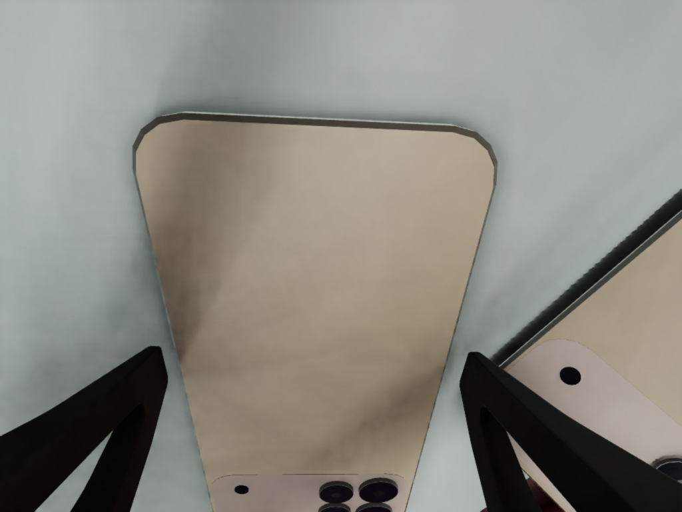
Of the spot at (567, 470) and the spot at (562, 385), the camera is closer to the spot at (567, 470).
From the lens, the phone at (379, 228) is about 9.0 cm away.
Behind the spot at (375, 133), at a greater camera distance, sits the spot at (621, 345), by 2.4 cm.
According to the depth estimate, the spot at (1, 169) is 8.7 cm from the camera.
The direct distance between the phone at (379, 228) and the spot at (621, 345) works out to 7.3 cm.
